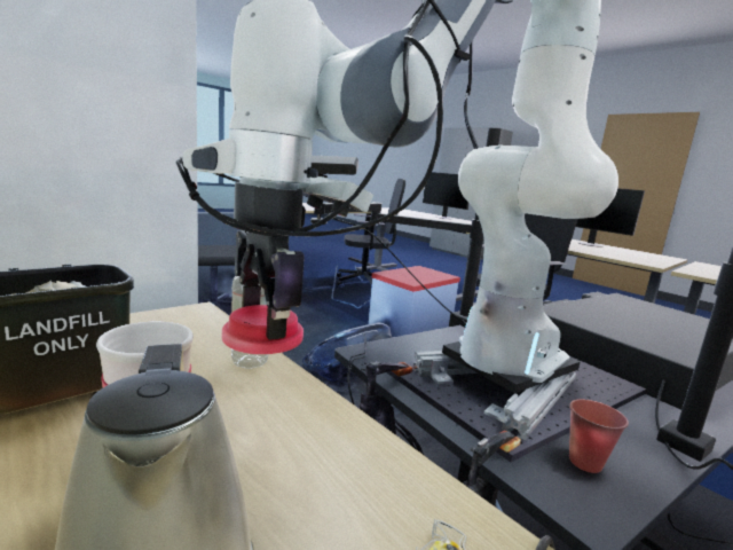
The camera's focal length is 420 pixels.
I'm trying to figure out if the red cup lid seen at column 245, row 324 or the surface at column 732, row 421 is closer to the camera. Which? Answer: red cup lid seen at column 245, row 324
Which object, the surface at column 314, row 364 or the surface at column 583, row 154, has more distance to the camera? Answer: surface at column 314, row 364
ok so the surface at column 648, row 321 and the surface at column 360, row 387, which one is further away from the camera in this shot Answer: surface at column 360, row 387
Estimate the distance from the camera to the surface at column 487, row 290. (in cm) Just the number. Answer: 73.6
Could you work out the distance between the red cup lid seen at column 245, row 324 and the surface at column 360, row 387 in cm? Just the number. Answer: 193.5
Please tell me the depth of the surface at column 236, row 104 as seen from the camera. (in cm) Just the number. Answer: 42.1
